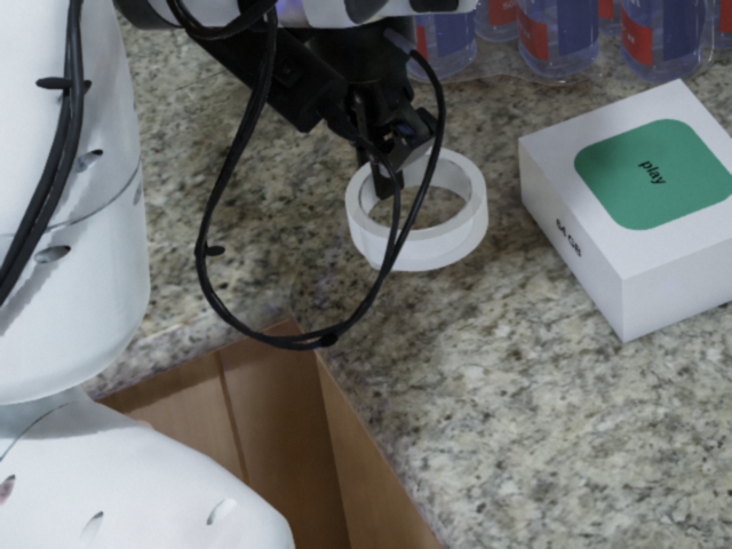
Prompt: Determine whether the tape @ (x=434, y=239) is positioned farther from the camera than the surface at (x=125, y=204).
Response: Yep.

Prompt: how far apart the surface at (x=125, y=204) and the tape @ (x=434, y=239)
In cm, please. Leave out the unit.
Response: 59

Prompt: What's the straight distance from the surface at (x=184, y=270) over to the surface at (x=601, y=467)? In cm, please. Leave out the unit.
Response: 36

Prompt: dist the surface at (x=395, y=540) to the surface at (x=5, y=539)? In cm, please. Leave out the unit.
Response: 72

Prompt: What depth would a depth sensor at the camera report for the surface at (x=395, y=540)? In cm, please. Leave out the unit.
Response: 155

